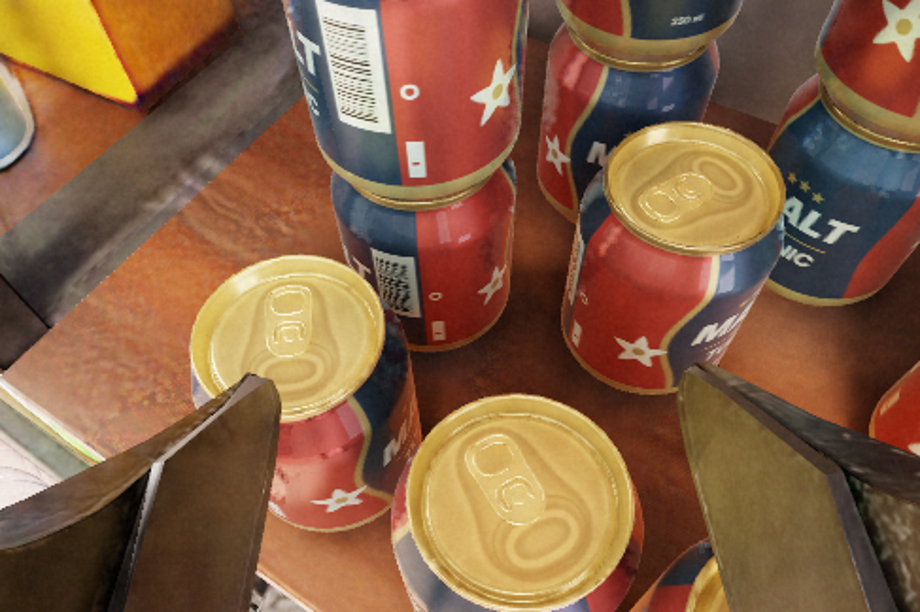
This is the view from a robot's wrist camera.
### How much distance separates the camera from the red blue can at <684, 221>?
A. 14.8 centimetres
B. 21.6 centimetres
B

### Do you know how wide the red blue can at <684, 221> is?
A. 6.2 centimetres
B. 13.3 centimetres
A

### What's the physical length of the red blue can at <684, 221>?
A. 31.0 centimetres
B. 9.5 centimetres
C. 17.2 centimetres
B

